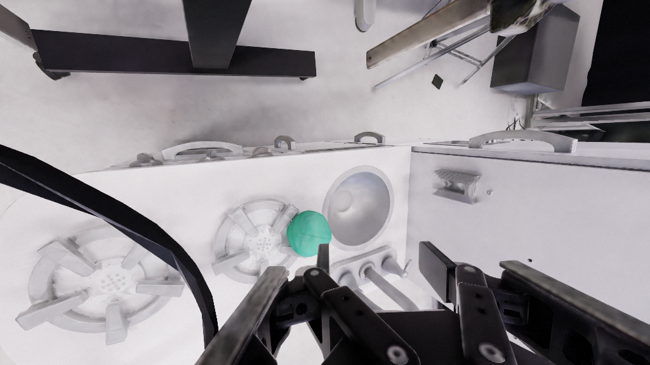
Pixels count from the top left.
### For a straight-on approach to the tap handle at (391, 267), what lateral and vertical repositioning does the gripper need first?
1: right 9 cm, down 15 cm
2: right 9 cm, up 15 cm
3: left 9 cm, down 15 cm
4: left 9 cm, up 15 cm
1: right 9 cm, down 15 cm

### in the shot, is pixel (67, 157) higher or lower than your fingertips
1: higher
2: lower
1: higher

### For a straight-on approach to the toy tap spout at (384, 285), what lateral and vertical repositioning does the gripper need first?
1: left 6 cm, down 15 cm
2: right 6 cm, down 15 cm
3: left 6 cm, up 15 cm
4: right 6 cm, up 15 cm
2: right 6 cm, down 15 cm

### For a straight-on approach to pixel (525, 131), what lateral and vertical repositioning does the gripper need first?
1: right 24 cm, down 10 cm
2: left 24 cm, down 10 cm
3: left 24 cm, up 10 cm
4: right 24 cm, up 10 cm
4: right 24 cm, up 10 cm

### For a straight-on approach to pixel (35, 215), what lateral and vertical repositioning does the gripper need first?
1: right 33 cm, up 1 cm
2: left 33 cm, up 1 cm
2: left 33 cm, up 1 cm

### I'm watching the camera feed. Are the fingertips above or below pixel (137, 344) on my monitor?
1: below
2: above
2: above

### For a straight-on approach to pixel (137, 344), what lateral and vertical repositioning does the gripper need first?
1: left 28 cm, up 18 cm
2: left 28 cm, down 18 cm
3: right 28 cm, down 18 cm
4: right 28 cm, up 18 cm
2: left 28 cm, down 18 cm

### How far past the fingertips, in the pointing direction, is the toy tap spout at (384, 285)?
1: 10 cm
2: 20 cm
2: 20 cm

